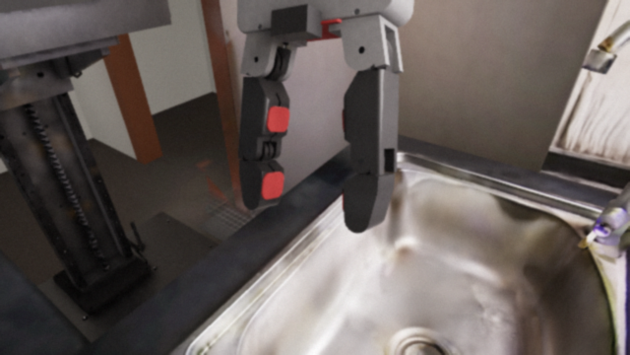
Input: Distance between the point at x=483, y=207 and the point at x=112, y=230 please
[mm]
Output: 843
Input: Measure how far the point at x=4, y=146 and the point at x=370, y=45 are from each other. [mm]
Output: 696
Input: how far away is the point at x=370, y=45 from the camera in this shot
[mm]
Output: 302
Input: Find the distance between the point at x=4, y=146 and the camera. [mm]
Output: 646
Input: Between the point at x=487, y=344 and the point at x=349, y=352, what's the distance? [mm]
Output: 221
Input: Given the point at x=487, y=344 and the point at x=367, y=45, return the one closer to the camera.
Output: point at x=367, y=45
